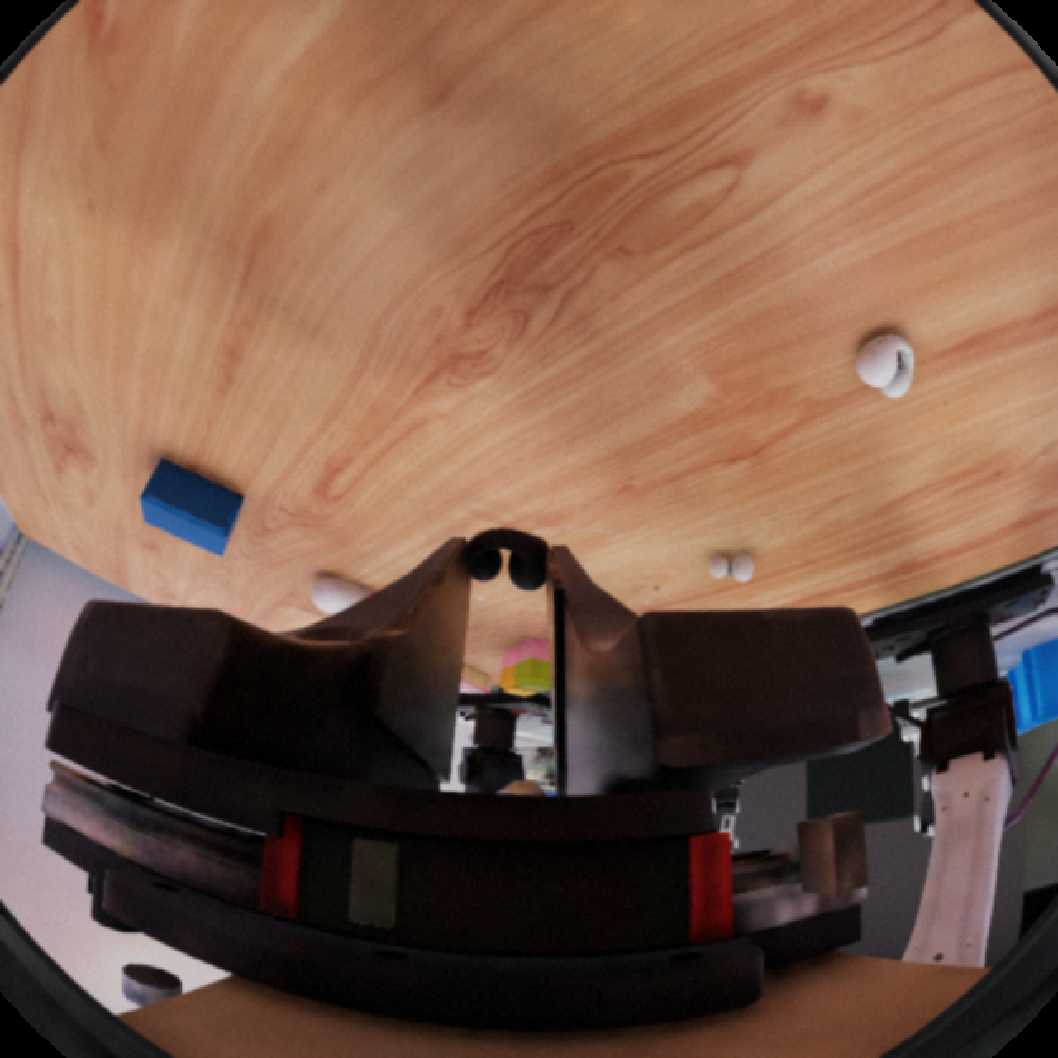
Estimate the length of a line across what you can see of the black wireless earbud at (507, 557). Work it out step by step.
Physical span: about 2.2 cm
Edges: (469, 552), (545, 563)
Span in the image = sqrt((545 - 469)^2 + (563 - 552)^2) = 77 px
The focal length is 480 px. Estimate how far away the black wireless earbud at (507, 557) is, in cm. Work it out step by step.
Distance from the camera = focal length * physical span / span in the image = 480 * 2.2 / 77 = 13.7 cm
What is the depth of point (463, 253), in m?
0.14
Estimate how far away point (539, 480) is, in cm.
23.4
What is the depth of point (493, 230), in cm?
12.7
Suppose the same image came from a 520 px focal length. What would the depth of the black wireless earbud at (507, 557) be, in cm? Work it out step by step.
Distance from the camera = focal length * physical span / span in the image = 520 * 2.2 / 77 = 14.9 cm
